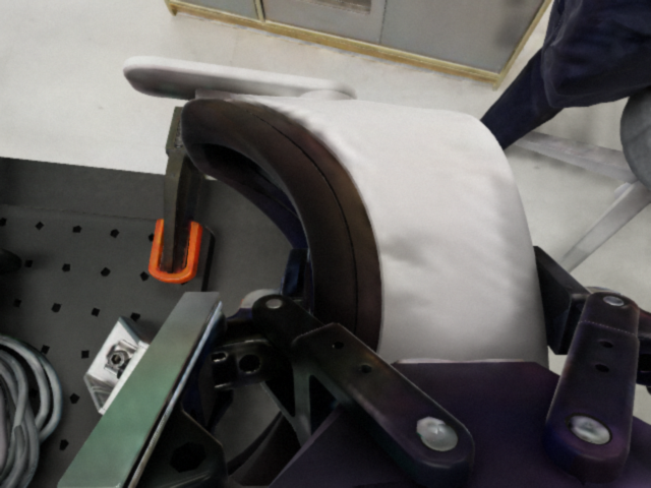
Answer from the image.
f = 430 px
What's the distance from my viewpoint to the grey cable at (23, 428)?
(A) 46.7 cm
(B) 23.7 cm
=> (B)
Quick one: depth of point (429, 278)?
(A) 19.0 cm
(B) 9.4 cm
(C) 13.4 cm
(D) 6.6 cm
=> (C)
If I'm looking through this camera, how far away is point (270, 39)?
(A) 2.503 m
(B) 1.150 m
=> (B)
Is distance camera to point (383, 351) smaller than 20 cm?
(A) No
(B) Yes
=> (B)
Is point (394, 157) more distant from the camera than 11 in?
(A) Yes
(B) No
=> (B)
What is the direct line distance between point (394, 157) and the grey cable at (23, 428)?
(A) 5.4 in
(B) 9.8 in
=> (B)
